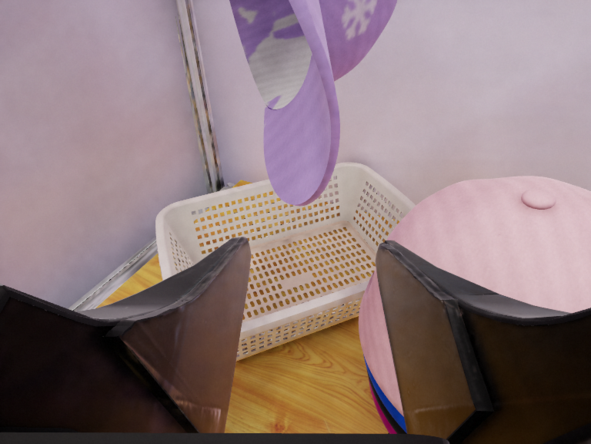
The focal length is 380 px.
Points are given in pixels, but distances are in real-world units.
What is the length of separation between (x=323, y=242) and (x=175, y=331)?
59.1 centimetres

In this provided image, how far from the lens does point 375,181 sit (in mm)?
618

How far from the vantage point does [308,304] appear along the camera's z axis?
0.42m

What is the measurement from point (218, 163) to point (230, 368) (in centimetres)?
73.9

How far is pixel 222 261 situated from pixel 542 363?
0.271 ft

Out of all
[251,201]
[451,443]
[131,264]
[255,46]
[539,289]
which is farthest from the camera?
[131,264]

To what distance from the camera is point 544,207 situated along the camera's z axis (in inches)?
7.25

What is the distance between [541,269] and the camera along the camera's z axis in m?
0.17

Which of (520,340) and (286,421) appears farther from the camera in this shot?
(286,421)

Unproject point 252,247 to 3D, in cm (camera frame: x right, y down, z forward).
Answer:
(-7.3, 4.2, 64.2)

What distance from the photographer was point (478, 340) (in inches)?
2.93

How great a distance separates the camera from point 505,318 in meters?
0.06

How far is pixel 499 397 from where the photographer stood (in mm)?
67

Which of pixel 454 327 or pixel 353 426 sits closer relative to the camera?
pixel 454 327

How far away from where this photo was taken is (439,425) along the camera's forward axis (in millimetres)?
89

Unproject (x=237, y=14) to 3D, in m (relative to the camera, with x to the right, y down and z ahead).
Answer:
(-0.047, -0.170, 0.313)

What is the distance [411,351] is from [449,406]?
26mm
